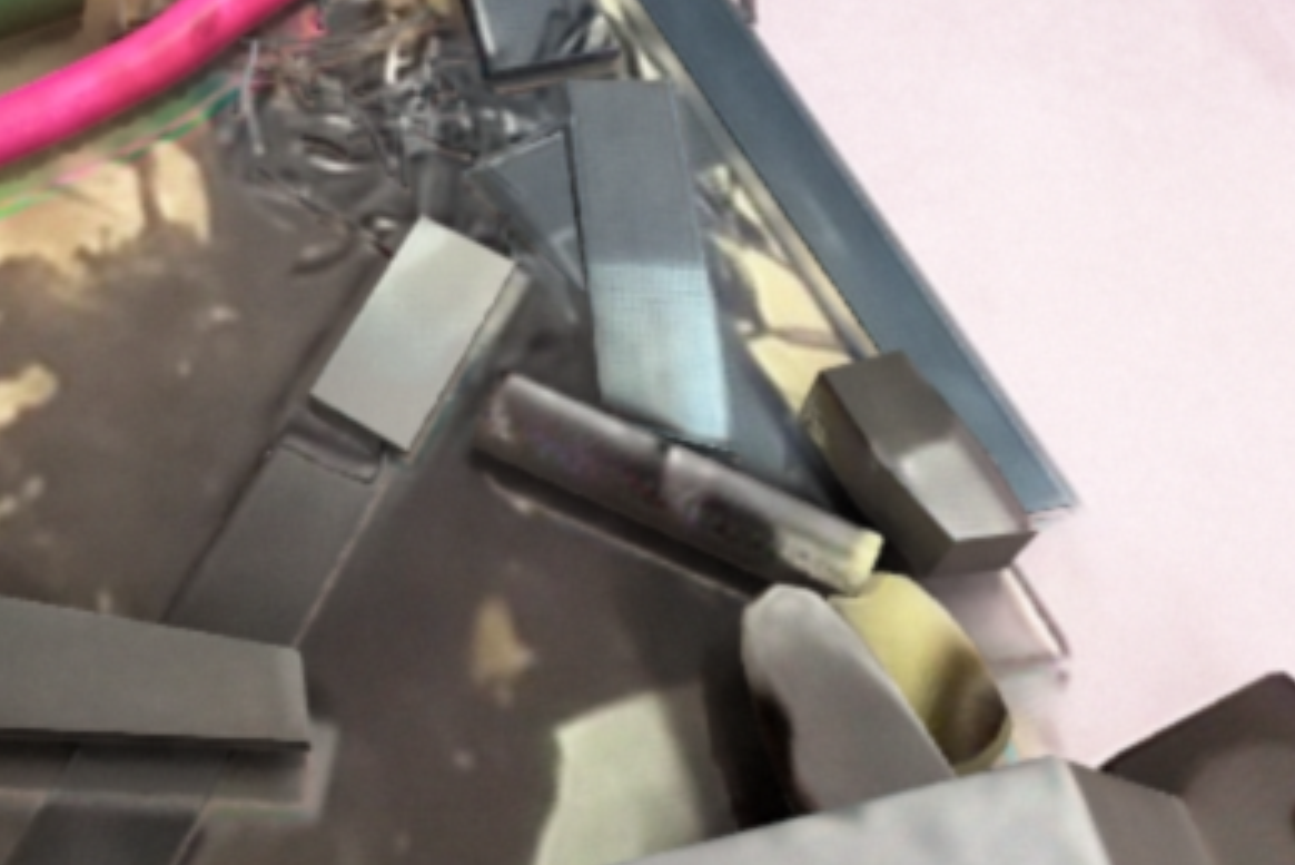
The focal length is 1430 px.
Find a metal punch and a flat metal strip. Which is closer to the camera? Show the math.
Metal punch: at (599, 449), depth ≈ 24.5 cm
Flat metal strip: at (639, 202), depth ≈ 28.1 cm
Depths: 24.5 < 28.1
Closer to the camera: metal punch
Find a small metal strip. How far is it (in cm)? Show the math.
Location: (425, 322)
Opposite edges: (367, 304), (461, 360)
Size in pixels = √((461 − 367)² + (360 − 304)²) = 109 px
Real size ≈ 2.1 cm
Distance from the camera = focal length × real size ÷ size in pixels = 1430 × 2.1 ÷ 109 = 27.6 cm
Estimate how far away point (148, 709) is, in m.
0.22
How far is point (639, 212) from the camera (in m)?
0.28
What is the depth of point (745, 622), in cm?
23.2
